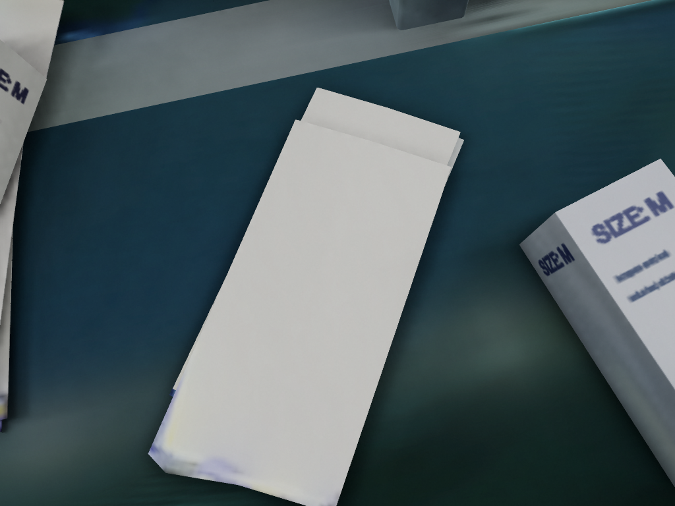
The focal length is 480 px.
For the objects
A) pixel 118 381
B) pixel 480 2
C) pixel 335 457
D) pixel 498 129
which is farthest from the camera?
pixel 480 2

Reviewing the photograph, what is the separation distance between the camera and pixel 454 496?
0.672 ft

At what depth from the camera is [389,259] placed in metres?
0.221

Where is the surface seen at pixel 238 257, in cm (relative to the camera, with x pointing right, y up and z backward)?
(-4.6, -0.2, -22.5)

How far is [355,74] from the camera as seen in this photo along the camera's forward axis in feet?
0.859

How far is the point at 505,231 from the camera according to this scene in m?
0.234

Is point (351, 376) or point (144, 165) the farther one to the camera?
point (144, 165)

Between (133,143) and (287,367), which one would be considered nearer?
(287,367)

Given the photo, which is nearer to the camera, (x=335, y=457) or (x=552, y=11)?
(x=335, y=457)

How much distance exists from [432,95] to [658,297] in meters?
0.144

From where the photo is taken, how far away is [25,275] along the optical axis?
0.240m

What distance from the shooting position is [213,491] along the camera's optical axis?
210mm

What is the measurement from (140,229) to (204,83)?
8.8 centimetres

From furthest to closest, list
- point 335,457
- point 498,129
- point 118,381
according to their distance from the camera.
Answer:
1. point 498,129
2. point 118,381
3. point 335,457

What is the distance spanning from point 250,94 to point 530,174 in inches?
5.99

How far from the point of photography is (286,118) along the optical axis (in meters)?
0.257

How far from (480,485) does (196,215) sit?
18.1cm

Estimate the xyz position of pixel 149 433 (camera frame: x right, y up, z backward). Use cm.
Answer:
(-8.4, -8.1, -21.7)

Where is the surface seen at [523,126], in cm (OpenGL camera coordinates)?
(9.6, 6.5, -24.9)

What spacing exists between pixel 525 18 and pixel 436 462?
23.5 cm

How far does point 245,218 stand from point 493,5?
18.2 cm

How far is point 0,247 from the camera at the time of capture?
0.749 feet

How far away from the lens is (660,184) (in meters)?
0.190
